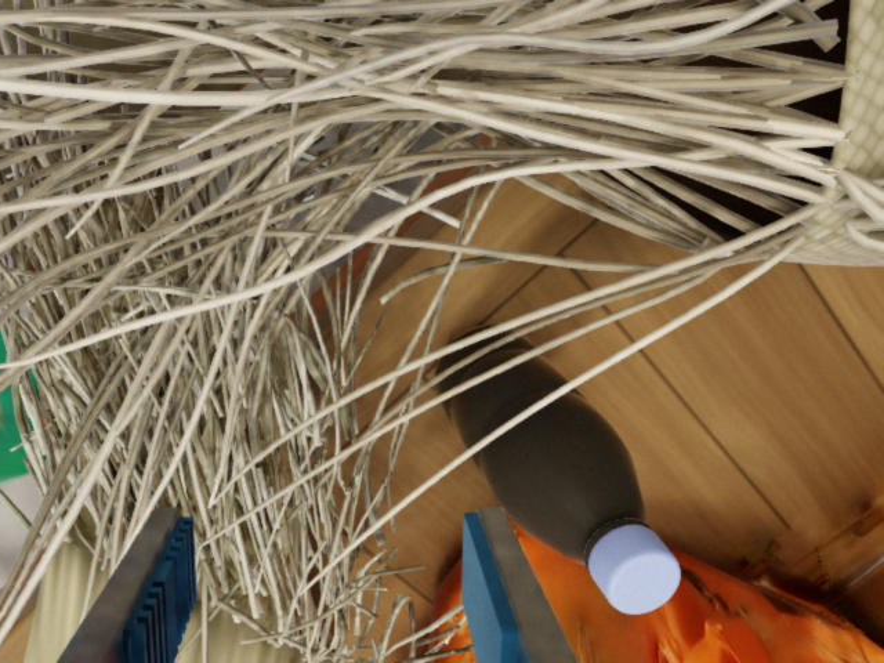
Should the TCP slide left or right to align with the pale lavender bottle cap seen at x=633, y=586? right
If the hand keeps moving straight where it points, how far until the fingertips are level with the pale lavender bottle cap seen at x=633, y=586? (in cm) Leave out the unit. 13
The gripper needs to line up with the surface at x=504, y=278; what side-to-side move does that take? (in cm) 10 to the right
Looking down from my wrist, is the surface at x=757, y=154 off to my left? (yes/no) no
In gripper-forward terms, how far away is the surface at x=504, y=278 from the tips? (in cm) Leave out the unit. 33
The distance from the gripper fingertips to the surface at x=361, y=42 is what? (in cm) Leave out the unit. 16
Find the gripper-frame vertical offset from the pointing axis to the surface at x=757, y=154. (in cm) 9 up
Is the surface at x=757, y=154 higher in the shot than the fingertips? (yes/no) yes
